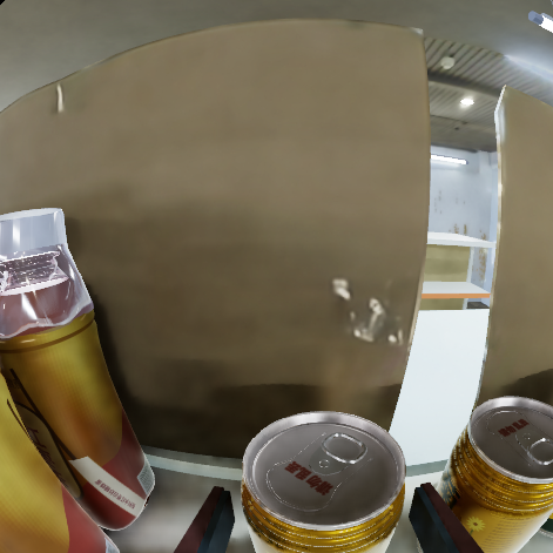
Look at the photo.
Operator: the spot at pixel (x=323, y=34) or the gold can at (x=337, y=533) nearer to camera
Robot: The gold can at (x=337, y=533)
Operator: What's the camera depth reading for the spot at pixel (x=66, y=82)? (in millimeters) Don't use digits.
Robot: One hundred ten millimetres
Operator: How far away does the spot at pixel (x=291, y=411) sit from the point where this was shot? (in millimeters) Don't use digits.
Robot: One hundred sixty-five millimetres
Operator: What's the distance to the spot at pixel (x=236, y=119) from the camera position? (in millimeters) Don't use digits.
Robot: One hundred fifteen millimetres
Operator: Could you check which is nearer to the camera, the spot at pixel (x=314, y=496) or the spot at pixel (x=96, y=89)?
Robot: The spot at pixel (x=314, y=496)
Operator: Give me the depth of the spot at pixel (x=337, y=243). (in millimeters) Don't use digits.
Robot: One hundred twenty-nine millimetres
